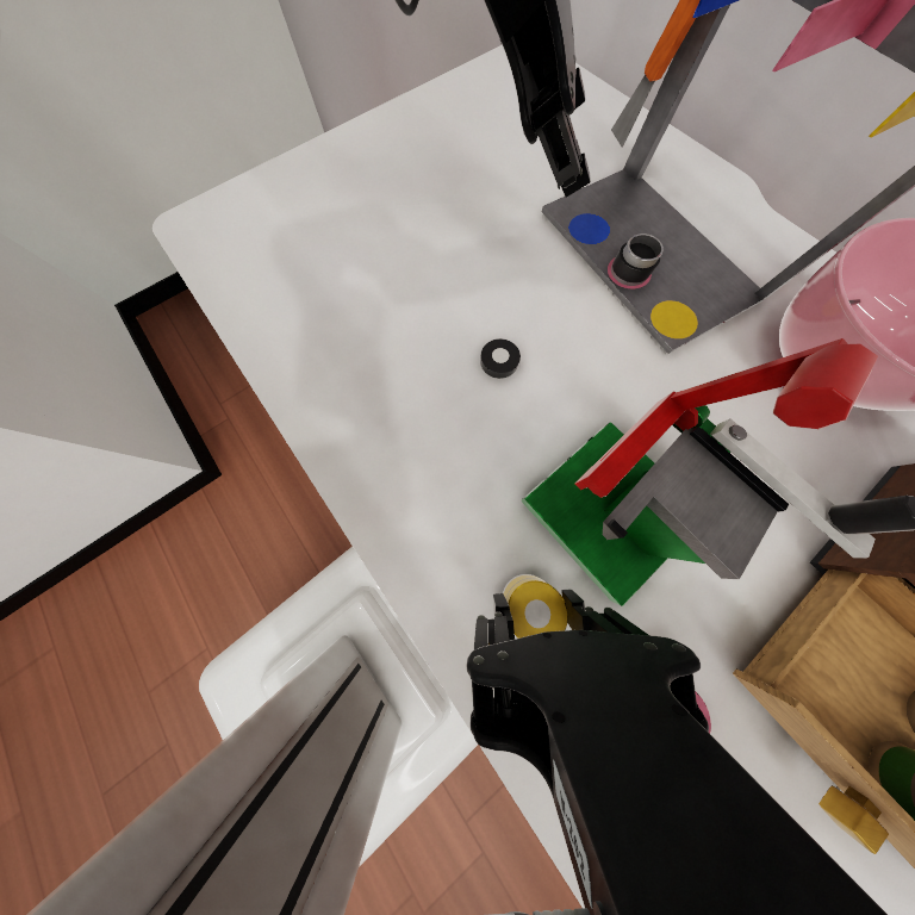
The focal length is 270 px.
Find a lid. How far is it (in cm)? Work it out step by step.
Position in the image: (492, 358)
Endpoints: (481, 354), (519, 363)
Apparent size = √((519 − 481)² + (363 − 354)²) = 39 px
Physical size ≈ 3.6 cm
Depth = focal length × physical size ÷ apparent size = 270 × 3.6 ÷ 39 = 24.9 cm
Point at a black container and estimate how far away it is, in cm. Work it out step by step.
Position in the image: (632, 255)
Endpoints: (621, 247), (652, 271)
Apparent size = √((652 − 621)² + (271 − 247)²) = 39 px
Physical size ≈ 3.8 cm
Depth = focal length × physical size ÷ apparent size = 270 × 3.8 ÷ 39 = 26.3 cm
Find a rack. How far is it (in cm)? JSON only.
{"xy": [714, 293], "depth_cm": 26.7}
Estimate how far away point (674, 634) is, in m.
0.201
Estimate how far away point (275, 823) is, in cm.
26.0
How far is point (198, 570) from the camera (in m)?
0.919
